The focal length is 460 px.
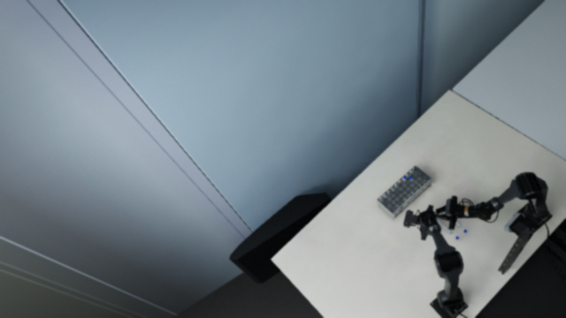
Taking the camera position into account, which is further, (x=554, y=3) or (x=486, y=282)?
(x=554, y=3)

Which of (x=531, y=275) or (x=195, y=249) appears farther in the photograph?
(x=195, y=249)

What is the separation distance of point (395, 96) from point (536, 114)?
0.781 meters

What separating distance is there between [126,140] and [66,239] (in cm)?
58.4

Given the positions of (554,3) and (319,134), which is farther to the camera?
(554,3)

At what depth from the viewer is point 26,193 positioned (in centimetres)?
165.3

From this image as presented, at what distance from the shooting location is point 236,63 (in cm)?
178.6

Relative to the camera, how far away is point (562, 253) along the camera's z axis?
205.4cm

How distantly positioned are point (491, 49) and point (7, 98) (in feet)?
10.220

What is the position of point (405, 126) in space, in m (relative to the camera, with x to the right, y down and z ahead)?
(0.863, -0.227, 3.222)

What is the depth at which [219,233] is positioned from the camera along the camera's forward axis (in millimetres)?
2572

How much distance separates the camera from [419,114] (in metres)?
3.238

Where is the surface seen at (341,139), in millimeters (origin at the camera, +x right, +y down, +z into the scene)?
(352, -119, 2735)

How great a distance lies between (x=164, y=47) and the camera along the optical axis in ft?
5.018

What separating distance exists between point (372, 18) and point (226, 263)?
5.602 ft

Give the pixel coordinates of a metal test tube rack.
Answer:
(398, 207)

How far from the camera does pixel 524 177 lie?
1.799 meters

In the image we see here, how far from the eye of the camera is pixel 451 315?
78.83 inches
